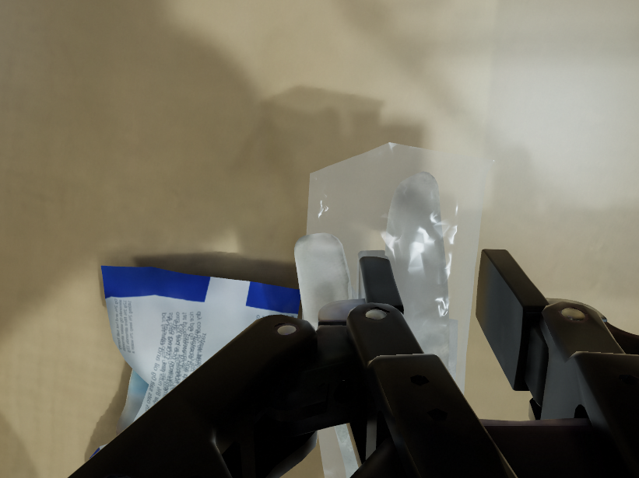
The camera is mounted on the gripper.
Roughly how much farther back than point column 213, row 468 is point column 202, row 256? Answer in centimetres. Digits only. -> 13.8
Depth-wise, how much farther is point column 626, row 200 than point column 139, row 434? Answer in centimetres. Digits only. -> 12.7
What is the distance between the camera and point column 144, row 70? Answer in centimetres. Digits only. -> 19.7
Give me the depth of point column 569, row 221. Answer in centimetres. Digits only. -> 22.0
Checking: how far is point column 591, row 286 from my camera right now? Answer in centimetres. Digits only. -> 22.9
